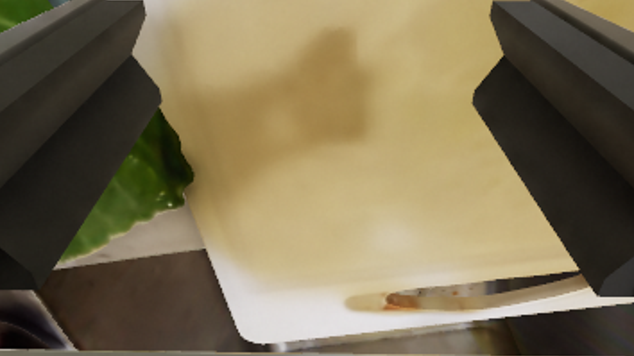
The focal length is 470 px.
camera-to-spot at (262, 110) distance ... 8 in
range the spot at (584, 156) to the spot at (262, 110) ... 6 in
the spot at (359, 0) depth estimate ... 7 in
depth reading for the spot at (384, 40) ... 8 in
